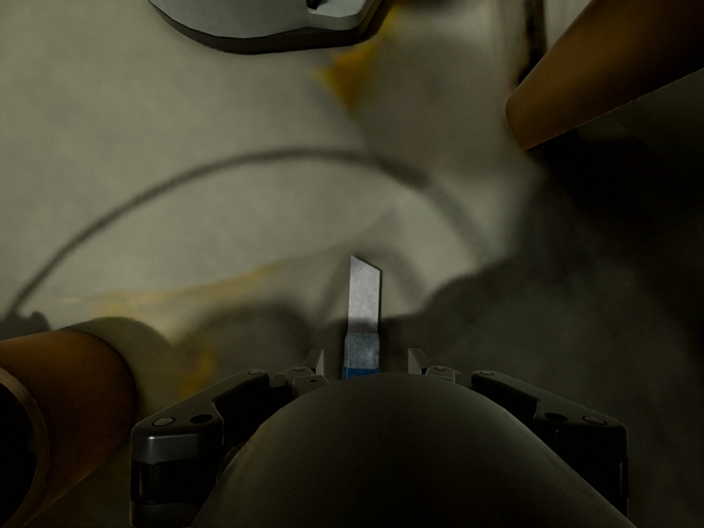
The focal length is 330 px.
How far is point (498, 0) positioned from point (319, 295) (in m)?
0.219

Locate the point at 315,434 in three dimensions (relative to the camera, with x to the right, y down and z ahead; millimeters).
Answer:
(-5, 23, 45)

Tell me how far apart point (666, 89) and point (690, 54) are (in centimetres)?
13.6

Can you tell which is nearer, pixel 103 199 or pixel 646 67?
pixel 646 67

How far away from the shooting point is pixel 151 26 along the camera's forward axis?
208mm

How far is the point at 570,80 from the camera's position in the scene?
15.7cm

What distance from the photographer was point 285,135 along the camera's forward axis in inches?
8.17

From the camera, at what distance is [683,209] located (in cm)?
21.0

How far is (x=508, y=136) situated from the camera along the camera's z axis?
0.687 ft

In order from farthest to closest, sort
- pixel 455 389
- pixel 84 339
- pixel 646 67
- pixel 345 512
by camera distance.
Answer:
pixel 84 339 → pixel 646 67 → pixel 455 389 → pixel 345 512

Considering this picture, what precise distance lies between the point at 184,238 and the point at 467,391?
195 mm

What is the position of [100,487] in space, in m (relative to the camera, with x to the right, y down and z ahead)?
(-0.153, 0.136, 0.201)

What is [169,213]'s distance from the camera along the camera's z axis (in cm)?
20.5

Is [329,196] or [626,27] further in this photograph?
[329,196]

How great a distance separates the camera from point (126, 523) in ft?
0.660

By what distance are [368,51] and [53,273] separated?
0.785ft

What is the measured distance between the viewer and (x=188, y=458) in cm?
9.0
